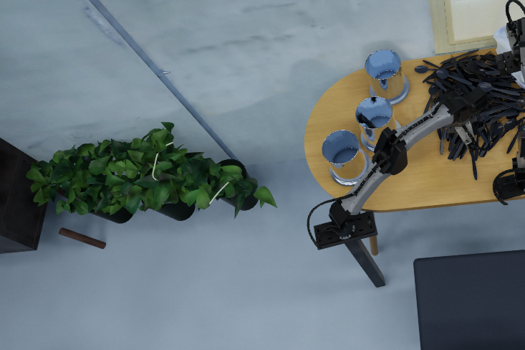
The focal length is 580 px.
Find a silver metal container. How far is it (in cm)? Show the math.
Position in the image: (383, 77)
Edges: (369, 80), (403, 74)
Apparent size = √((403 - 369)² + (80 - 74)²) = 35 px
Real size ≈ 12.2 cm
Depth = focal length × real size / apparent size = 580 × 12.2 / 35 = 202.2 cm
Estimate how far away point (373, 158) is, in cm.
176.0
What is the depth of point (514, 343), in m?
1.946
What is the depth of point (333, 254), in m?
2.720
